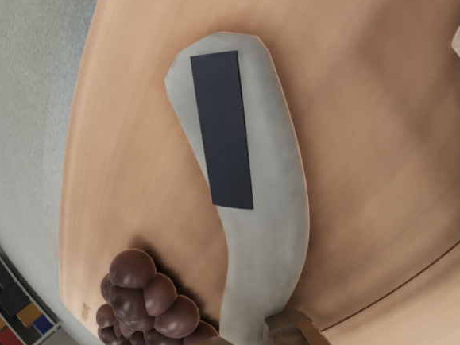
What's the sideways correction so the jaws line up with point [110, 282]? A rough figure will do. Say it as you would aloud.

left by six centimetres

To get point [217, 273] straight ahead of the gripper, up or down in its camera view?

up

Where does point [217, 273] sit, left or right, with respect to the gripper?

left

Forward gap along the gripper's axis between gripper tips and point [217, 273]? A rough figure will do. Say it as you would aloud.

two centimetres

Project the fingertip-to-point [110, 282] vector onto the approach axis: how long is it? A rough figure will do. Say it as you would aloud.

three centimetres

